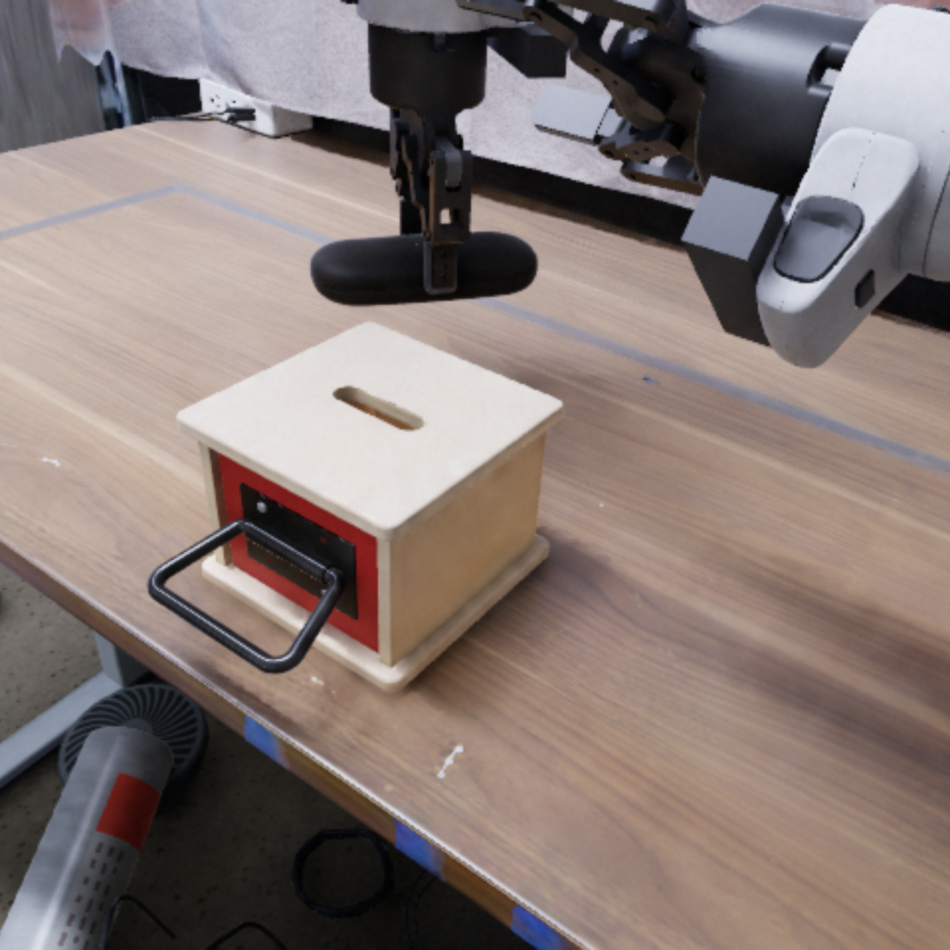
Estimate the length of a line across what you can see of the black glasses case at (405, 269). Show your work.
Real size: about 16.1 cm
Edge pixels: (311, 275), (538, 261)
Size in the image = sqrt((538 - 311)^2 + (275 - 261)^2) = 227 px
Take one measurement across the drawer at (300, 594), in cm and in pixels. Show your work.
Real size: about 10.6 cm
Edge pixels: (202, 539), (377, 637)
Size in the image = sqrt((377 - 202)^2 + (637 - 539)^2) = 201 px
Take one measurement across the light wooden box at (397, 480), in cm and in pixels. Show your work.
Real size: about 18.2 cm
Edge pixels: (288, 360), (502, 595)
Size in the image = sqrt((502 - 288)^2 + (595 - 360)^2) = 318 px
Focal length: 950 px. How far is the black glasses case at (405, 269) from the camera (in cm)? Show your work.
Distance = focal length * real size / size in the image = 950 * 16.1 / 227 = 67.4 cm
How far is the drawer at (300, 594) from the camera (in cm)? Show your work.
Distance = focal length * real size / size in the image = 950 * 10.6 / 201 = 50.1 cm
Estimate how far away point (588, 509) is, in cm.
63.9
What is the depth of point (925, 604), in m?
0.589
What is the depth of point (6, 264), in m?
0.868
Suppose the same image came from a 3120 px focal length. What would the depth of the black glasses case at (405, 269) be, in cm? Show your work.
Distance = focal length * real size / size in the image = 3120 * 16.1 / 227 = 221.3 cm
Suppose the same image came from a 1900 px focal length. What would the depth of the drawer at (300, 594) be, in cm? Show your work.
Distance = focal length * real size / size in the image = 1900 * 10.6 / 201 = 100.2 cm
